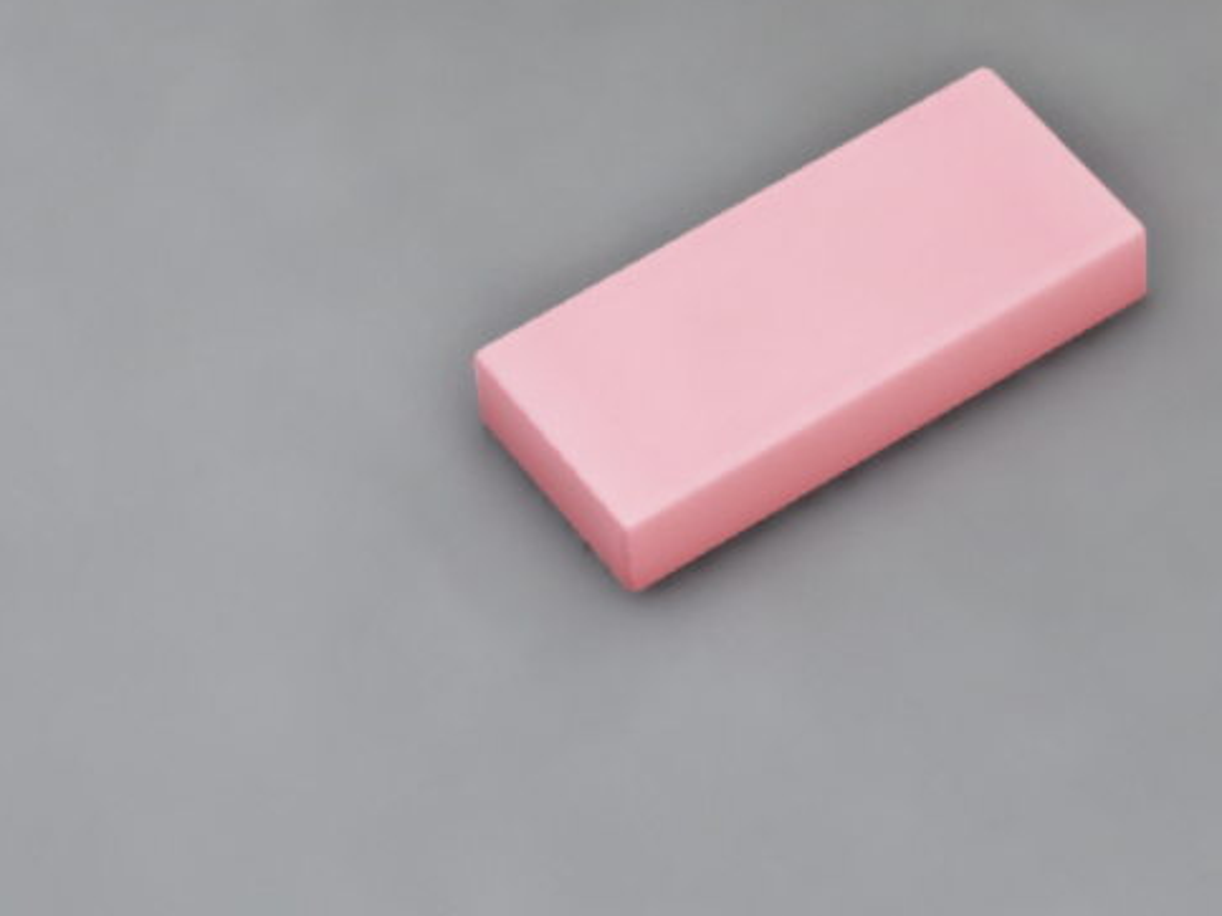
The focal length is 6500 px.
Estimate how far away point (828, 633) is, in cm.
43.1
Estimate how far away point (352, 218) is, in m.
0.46
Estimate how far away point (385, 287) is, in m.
0.45
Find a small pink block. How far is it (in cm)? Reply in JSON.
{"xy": [871, 229], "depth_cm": 44.4}
